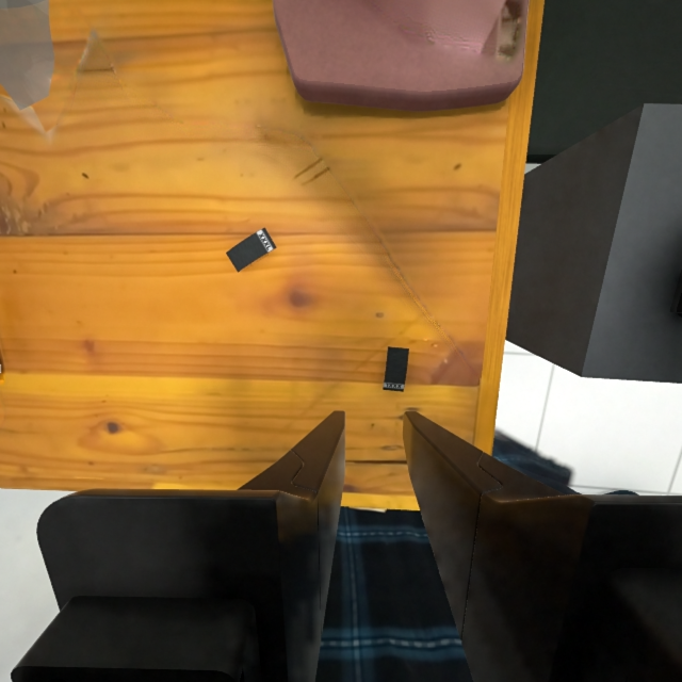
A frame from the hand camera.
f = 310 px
| viewer distance to the spot at <523, 33> | 13 cm |
| claw alignment to the spot at <643, 303> | right: 15 cm; up: 3 cm |
| horizontal and vertical fingertip correction for the spot at <523, 33> | right: 6 cm; up: 15 cm |
| sideways and up-down end effector shift to the spot at <634, 223> | right: 14 cm; up: 7 cm |
